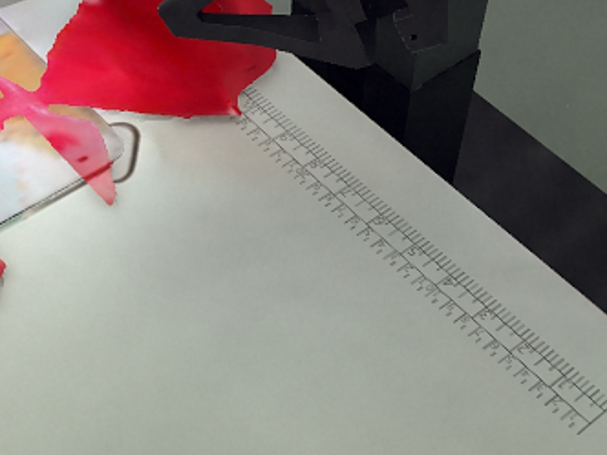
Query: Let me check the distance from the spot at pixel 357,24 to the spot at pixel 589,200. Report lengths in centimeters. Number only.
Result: 99.1
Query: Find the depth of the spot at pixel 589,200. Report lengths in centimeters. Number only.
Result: 140.0
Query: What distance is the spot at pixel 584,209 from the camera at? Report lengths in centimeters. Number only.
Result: 139.1
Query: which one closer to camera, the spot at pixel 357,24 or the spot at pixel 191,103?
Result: spot at pixel 357,24
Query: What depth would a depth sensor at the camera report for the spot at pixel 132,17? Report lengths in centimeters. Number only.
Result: 74.2
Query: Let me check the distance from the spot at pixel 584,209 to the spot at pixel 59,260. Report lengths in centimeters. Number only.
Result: 87.4
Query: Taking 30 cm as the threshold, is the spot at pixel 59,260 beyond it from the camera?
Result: yes
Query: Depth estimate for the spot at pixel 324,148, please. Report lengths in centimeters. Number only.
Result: 68.7
